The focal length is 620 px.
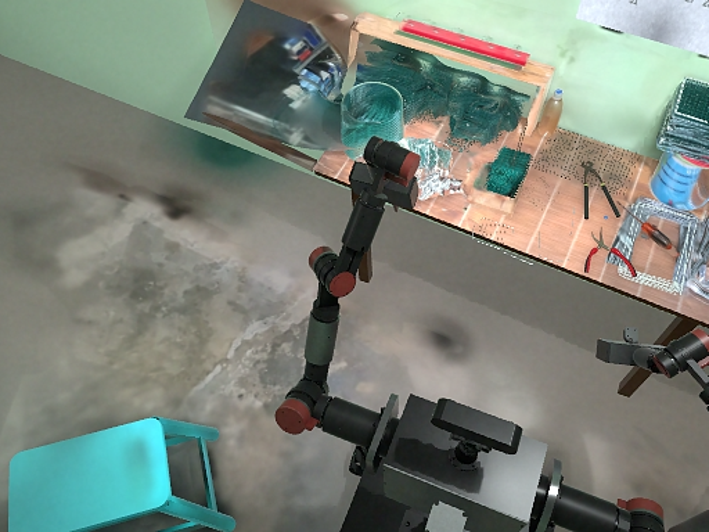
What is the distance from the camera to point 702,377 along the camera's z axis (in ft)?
3.667

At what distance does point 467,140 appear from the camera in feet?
7.044

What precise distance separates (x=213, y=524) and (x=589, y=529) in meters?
1.321

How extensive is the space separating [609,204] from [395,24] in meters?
0.942

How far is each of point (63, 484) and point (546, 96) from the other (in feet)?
6.461

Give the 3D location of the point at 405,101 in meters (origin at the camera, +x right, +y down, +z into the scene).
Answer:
(0.173, -0.560, 2.118)

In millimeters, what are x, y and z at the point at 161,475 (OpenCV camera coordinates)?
(-583, 633, 1874)

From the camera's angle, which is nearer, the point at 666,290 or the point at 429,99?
the point at 666,290

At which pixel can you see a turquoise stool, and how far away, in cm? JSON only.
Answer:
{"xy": [122, 485], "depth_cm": 186.4}

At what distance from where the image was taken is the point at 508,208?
197.3cm

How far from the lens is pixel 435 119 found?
221.0 cm

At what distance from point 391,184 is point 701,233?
3.773 ft

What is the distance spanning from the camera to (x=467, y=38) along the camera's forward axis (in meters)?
2.028

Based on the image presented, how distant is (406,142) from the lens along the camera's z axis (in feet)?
6.664

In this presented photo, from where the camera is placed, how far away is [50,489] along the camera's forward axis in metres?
1.869

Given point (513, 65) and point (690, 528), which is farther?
point (513, 65)

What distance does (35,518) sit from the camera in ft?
5.994

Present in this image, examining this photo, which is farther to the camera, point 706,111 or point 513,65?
point 513,65
